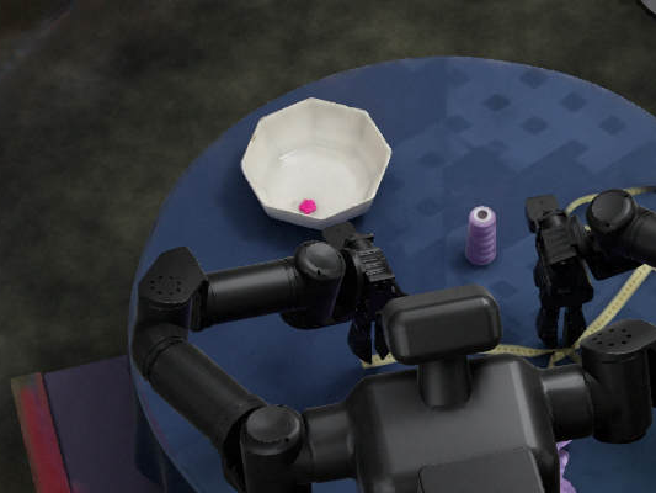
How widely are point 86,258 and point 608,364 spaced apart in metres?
1.898

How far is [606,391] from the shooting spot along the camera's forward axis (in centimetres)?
383.3

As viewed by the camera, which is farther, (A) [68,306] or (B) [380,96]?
(A) [68,306]

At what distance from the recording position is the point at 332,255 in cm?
413.8

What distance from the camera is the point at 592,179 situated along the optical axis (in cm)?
465.8

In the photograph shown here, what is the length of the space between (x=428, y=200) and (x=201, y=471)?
0.616m

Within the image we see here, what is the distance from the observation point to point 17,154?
18.627ft

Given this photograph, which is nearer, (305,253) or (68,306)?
(305,253)

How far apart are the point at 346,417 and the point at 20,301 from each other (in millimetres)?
1757

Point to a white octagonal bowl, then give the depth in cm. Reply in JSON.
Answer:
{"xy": [308, 146], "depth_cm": 470.0}

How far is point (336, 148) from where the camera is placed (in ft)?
15.404

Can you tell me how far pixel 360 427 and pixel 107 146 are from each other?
6.529 ft

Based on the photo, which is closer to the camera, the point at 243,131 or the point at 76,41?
the point at 243,131

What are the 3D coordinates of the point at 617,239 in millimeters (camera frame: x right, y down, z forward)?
(418, -10, 4190)

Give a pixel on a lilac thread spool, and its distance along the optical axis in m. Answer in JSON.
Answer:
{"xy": [483, 240], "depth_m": 4.509}

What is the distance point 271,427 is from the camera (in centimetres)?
380.6

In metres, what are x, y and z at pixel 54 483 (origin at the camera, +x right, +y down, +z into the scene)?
(-0.440, 0.382, 4.672)

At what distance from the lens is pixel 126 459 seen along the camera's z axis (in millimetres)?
4699

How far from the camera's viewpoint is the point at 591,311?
450.2cm
